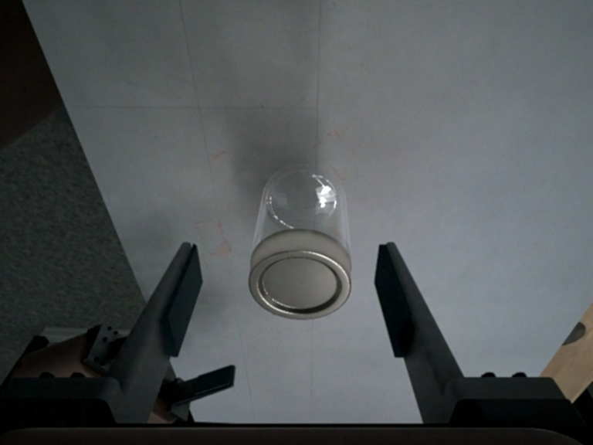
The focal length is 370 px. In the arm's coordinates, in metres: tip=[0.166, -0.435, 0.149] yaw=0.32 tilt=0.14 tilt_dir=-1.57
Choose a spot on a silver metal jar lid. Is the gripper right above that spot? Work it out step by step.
Silver metal jar lid: pixel (293, 283)
Spot straight below the gripper: (301, 117)
Error right in the image ~ -0.002 m
Error up in the image ~ -0.077 m
Image right, in the arm's axes = (cos(yaw), sin(yaw)) = (cos(0.32), sin(0.32)) = (0.949, 0.315)
Image up, in the arm's axes = (-sin(yaw), cos(yaw)) = (-0.315, 0.949)
Move = error right * image right + error up * image up = -0.002 * (0.949, 0.315) + (-0.077) * (-0.315, 0.949) = (0.022, -0.074) m
New position = tip + move = (0.166, -0.435) + (0.022, -0.074) = (0.188, -0.509) m
Distance to move = sqrt(0.022**2 + (-0.074)**2) = 0.077 m
Lined up (within 0.02 m)? 0.077 >= 0.02, so no
